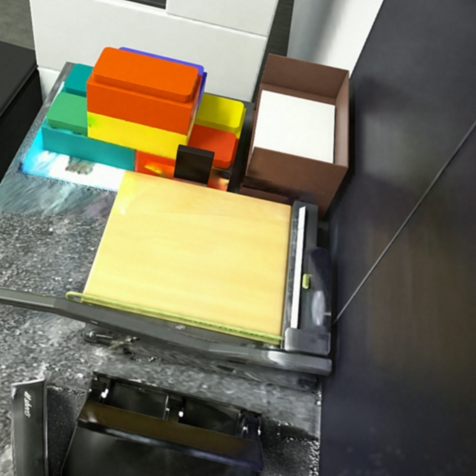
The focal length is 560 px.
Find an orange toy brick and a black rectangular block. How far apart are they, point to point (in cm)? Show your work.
Orange toy brick: at (117, 71), depth: about 95.1 cm
Black rectangular block: at (193, 158), depth: about 98.9 cm
Difference in the image plane: about 19.4 cm
Depth difference = 98.9 - 95.1 = 3.8 cm
Distance = sqrt(difference in the image plane^2 + depth difference^2) = sqrt(19.4^2 + 3.8^2) = 19.8 cm
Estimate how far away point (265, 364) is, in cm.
83.8
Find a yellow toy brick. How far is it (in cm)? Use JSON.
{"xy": [158, 144], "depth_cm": 102.7}
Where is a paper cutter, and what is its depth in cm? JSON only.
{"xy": [237, 312], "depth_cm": 88.2}
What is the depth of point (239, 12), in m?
1.426
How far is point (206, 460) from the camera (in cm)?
77.6
